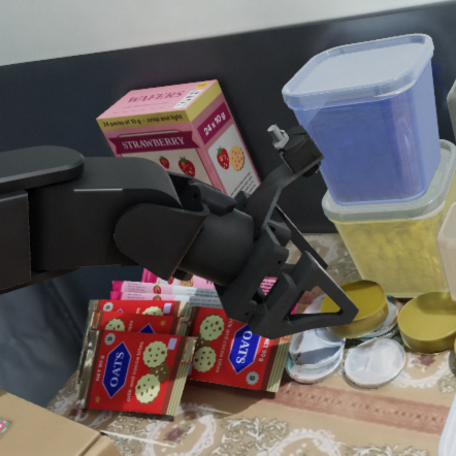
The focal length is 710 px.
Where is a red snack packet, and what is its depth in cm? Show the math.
Pixel: (133, 366)
Edges: (133, 411), (140, 332)
Size in the image = √((140 - 133)² + (411 - 332)²) = 79 px
True size ≈ 7.0 cm
Depth = focal length · true size / size in the image = 710 · 7.0 / 79 = 62.9 cm
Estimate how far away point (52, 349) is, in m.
0.921
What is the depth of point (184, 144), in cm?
66.3
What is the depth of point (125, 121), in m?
0.672
